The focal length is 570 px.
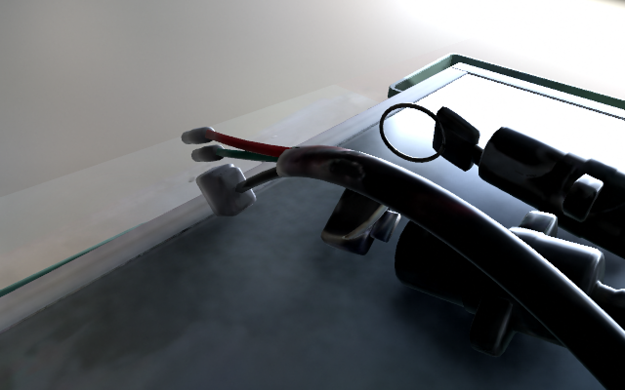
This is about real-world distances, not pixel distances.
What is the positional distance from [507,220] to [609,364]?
11.8 centimetres

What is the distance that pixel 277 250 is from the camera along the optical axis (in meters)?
0.167

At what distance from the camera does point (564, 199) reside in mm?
166

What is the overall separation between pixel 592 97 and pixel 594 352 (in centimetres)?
181.0

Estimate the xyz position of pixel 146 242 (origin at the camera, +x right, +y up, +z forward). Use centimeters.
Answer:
(-4.7, -1.3, 16.3)

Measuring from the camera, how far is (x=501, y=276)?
8.5 centimetres

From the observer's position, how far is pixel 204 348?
0.133 meters

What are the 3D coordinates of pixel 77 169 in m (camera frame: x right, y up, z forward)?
(-0.716, 0.079, 1.752)

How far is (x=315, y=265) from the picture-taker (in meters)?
0.162

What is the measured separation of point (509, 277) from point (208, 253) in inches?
3.84

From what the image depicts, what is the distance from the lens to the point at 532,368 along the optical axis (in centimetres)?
13.7

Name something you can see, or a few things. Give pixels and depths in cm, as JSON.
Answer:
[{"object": "key", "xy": [452, 134], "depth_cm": 19.6}]

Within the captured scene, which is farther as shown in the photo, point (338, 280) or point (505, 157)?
point (505, 157)

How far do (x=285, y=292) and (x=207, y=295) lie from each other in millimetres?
20

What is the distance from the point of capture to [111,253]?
15.8 centimetres

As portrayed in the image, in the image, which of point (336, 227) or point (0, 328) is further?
point (336, 227)

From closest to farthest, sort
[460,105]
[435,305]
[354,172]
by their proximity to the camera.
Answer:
[354,172]
[435,305]
[460,105]

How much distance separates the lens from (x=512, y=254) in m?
0.085
